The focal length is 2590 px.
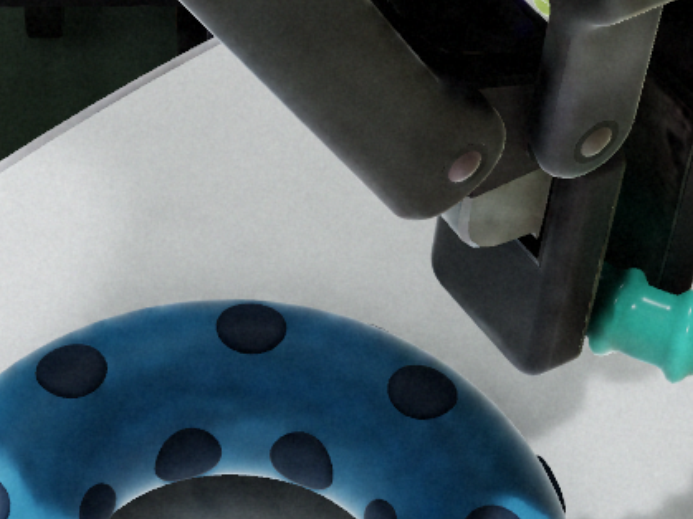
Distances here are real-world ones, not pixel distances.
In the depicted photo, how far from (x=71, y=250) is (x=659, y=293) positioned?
0.146 metres

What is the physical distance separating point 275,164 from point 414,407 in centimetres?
8.3

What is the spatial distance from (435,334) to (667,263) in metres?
0.117

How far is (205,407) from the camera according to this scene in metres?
0.375

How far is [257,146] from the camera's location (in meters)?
0.444

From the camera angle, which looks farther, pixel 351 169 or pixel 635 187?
pixel 635 187

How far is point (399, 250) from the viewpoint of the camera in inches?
16.88

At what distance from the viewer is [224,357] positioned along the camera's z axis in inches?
14.80

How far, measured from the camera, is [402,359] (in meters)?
0.377

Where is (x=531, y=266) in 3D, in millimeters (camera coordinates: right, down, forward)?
(21, 1, 294)

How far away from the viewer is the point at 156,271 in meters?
0.422

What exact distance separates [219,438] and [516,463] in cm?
4.4

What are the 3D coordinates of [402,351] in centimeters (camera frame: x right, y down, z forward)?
(0.8, 1.3, 37.9)

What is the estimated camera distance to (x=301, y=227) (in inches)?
16.97

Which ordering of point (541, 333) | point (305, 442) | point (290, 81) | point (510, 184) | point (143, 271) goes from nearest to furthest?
point (290, 81)
point (510, 184)
point (541, 333)
point (305, 442)
point (143, 271)

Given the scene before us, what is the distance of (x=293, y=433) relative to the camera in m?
0.375
